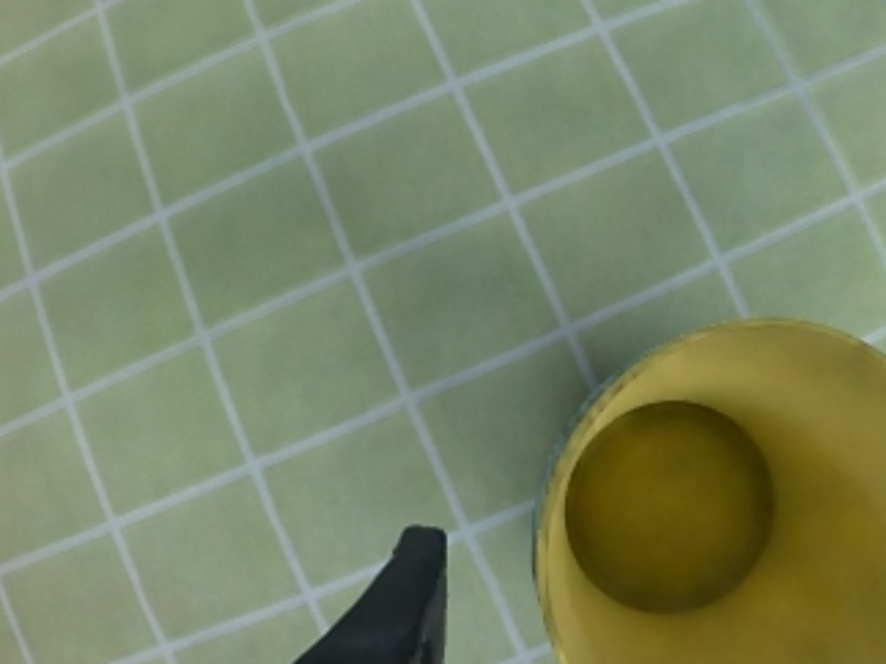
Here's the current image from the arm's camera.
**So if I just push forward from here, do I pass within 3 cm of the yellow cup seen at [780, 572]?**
No.

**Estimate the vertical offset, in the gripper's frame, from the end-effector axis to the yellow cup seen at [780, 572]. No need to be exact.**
Down by 4 cm.

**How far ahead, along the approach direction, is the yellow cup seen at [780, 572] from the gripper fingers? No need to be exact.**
6 cm.

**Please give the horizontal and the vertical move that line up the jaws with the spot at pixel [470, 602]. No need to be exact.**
Left by 5 cm, down by 7 cm.

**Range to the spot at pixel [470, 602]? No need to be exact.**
22 cm.

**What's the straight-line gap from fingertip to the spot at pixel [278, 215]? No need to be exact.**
17 cm.

